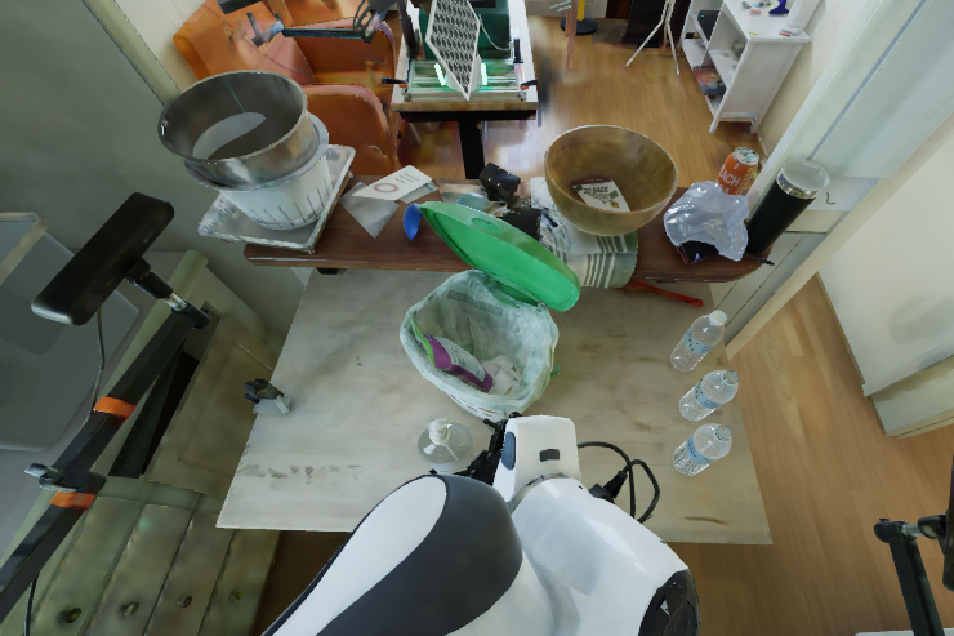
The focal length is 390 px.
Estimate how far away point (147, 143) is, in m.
0.79
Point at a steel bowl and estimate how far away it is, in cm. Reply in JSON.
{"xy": [279, 130], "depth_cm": 85.7}
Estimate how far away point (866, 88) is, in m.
0.65
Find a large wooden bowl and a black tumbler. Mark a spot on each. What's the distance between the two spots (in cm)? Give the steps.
Large wooden bowl: pixel (616, 194), depth: about 92.9 cm
Black tumbler: pixel (761, 239), depth: about 84.8 cm
Difference across the image: about 32.2 cm
Depth difference = 92.9 - 84.8 = 8.1 cm
Total distance = sqrt(difference across the image^2 + depth difference^2) = sqrt(32.2^2 + 8.1^2) = 33.2 cm
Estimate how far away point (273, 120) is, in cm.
84.1
